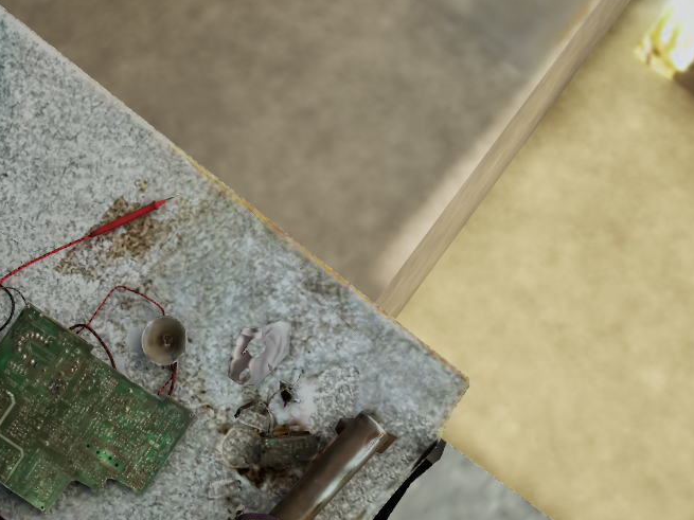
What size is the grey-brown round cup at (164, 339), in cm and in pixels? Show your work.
Actual size: about 5.8 cm
Edges: (164, 315), (164, 365)
Size in the image = 365 - 315 = 50 px
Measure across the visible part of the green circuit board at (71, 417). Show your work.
Actual size: about 18.0 cm
Edges: (20, 495), (107, 364)
Size in the image = sqrt((107 - 20)^2 + (495 - 364)^2) = 157 px
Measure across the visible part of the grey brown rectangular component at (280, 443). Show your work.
Actual size: about 7.0 cm
Edges: (260, 445), (319, 440)
Size in the image = sqrt((319 - 260)^2 + (445 - 440)^2) = 59 px
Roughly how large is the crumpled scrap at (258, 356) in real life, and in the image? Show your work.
Actual size: about 8.0 cm
Edges: (249, 388), (268, 324)
Size in the image = sqrt((268 - 249)^2 + (388 - 324)^2) = 67 px
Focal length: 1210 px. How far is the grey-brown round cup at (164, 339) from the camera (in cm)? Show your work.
Depth = focal length * actual size / size in the image = 1210 * 5.8 / 50 = 140.4 cm
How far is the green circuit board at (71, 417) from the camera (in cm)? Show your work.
Depth = focal length * actual size / size in the image = 1210 * 18.0 / 157 = 138.7 cm
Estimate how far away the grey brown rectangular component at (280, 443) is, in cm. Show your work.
Depth = focal length * actual size / size in the image = 1210 * 7.0 / 59 = 143.6 cm
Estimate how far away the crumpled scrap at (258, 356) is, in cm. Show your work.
Depth = focal length * actual size / size in the image = 1210 * 8.0 / 67 = 144.5 cm
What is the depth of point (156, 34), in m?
2.50
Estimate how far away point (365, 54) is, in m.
2.45
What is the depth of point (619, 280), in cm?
268.6
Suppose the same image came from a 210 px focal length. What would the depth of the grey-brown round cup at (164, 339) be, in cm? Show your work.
Depth = focal length * actual size / size in the image = 210 * 5.8 / 50 = 24.4 cm
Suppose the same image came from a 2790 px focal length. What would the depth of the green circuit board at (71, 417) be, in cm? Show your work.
Depth = focal length * actual size / size in the image = 2790 * 18.0 / 157 = 319.9 cm
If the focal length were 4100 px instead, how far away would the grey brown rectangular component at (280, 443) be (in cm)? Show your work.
Depth = focal length * actual size / size in the image = 4100 * 7.0 / 59 = 486.4 cm
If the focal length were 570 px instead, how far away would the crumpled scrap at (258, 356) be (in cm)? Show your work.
Depth = focal length * actual size / size in the image = 570 * 8.0 / 67 = 68.1 cm
